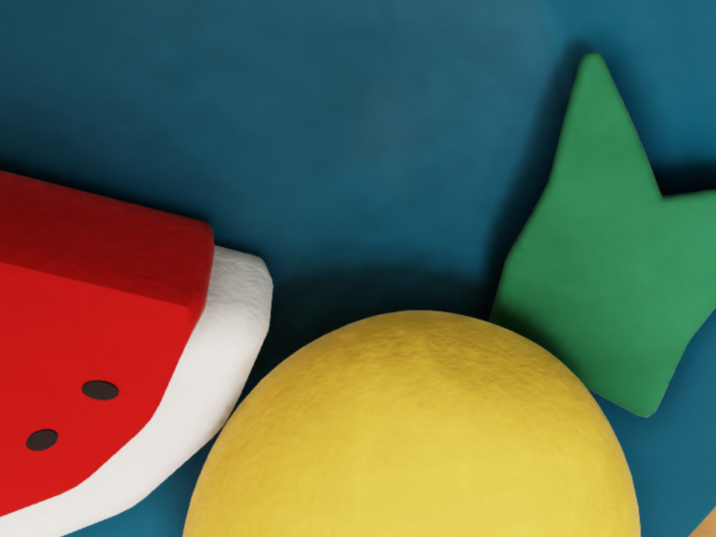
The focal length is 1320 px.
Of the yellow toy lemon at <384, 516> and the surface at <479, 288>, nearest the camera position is the yellow toy lemon at <384, 516>.
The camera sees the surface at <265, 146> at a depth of 228 mm.
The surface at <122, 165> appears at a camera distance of 230 mm.
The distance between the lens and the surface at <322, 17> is 215 mm.
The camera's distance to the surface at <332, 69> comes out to 220 mm.
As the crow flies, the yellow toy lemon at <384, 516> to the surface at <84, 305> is 58 mm.
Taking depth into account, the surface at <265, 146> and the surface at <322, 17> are 25 mm apart.
